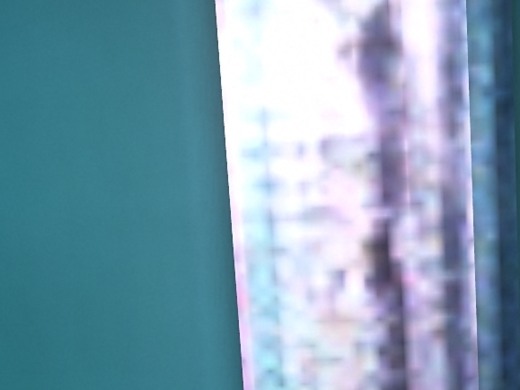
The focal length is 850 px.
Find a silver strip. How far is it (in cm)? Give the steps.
Location: (425, 236)
Opposite edges: (225, 144), (514, 123)
Apparent size = √((514 - 225)² + (144 - 123)²) = 290 px
Real size ≈ 3.8 cm
Depth = focal length · real size / apparent size = 850 · 3.8 / 290 = 11.1 cm
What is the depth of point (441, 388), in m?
0.11
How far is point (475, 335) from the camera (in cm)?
11.3
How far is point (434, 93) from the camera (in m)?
0.11
